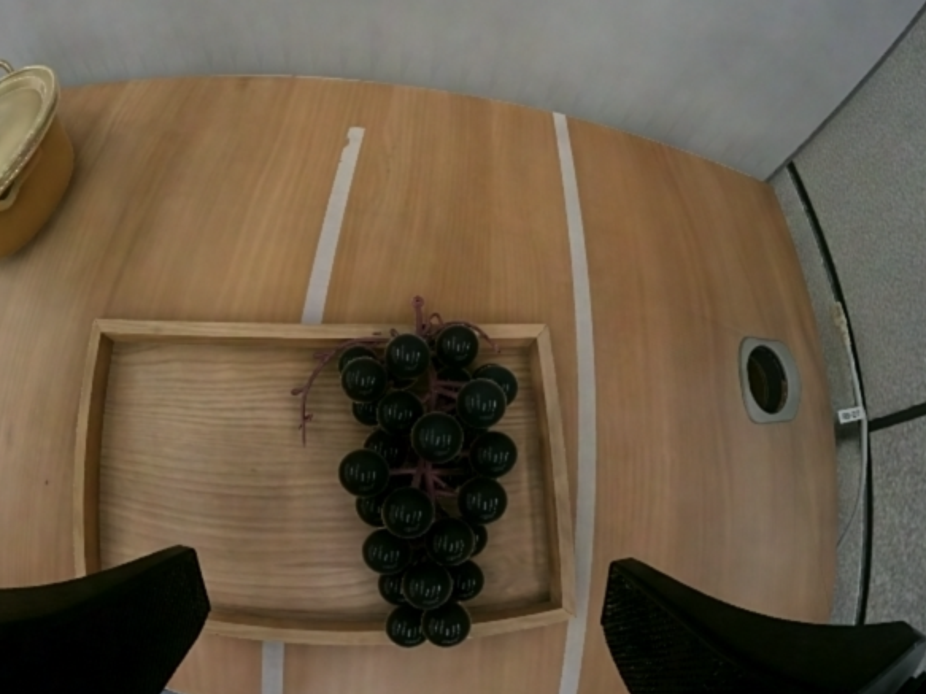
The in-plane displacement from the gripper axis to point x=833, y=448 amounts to 0.357m right and 0.059m down.
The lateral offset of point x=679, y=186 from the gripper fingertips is 0.222m right.
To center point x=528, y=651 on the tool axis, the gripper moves 0.059m right and 0.121m down.
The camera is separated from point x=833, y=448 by 0.242m.
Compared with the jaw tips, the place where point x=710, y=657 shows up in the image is lower.
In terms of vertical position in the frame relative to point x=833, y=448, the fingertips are further down.
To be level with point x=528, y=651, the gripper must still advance 0.094m.
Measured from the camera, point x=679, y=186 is 0.324m away.
